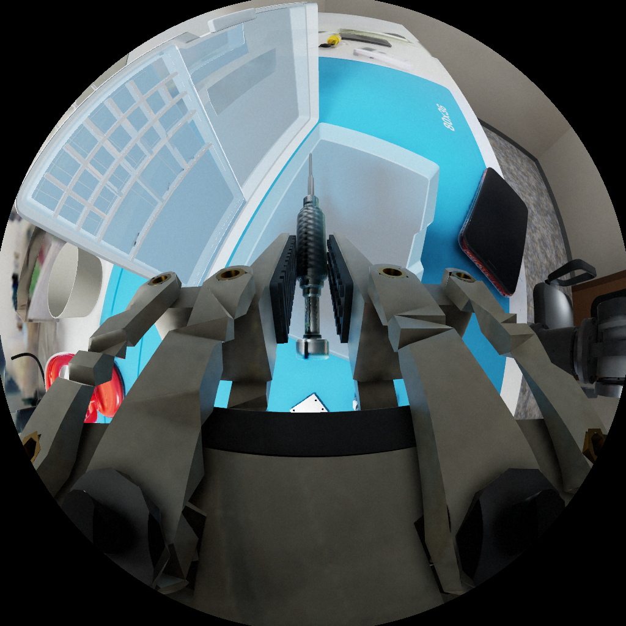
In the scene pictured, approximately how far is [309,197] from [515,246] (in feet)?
0.65

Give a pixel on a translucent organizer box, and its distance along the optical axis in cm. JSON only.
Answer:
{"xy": [237, 101], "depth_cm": 7.6}

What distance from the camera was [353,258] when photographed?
0.209ft

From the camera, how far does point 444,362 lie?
0.02 meters

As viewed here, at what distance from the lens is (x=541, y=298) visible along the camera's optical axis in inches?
22.73

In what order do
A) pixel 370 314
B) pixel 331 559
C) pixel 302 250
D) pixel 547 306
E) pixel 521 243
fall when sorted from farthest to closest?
pixel 547 306 → pixel 521 243 → pixel 302 250 → pixel 370 314 → pixel 331 559

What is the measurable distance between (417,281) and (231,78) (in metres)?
0.13

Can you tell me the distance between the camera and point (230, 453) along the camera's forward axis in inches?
0.66

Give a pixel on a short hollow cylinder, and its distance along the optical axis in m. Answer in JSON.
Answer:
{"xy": [81, 291], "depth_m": 0.117}

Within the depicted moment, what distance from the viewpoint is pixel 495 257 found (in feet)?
0.44

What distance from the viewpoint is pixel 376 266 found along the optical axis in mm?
44

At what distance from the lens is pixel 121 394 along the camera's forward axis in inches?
4.93

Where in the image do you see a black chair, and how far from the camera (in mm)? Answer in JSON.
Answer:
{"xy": [552, 312], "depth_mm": 563}

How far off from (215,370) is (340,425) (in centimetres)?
1.5

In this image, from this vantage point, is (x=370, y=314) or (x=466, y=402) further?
(x=370, y=314)

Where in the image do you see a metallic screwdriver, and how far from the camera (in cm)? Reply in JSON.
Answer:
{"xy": [309, 249], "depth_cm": 9.6}

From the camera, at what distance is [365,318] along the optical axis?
4.2cm

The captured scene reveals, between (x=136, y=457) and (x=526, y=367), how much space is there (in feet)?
0.15

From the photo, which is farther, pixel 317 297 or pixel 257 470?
pixel 317 297

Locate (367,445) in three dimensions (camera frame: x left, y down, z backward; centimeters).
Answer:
(-0.5, 1.3, -1.8)

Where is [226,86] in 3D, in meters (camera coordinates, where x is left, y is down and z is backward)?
(0.044, -0.114, -0.062)
